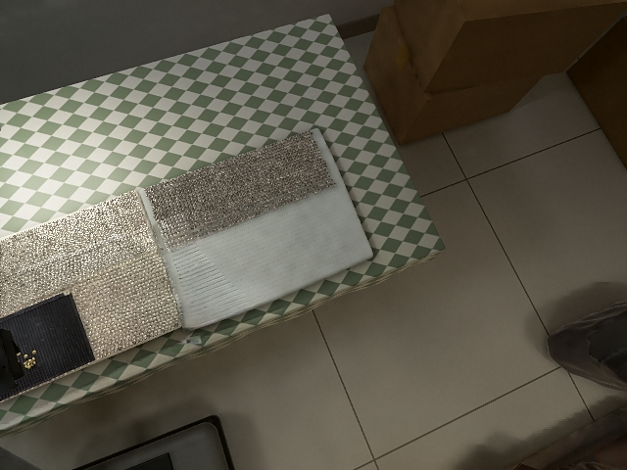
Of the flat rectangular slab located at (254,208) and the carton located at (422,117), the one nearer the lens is the flat rectangular slab.
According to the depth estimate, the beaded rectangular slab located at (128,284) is 0.87 m from the camera.
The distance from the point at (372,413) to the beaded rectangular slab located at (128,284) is 1.03 m.
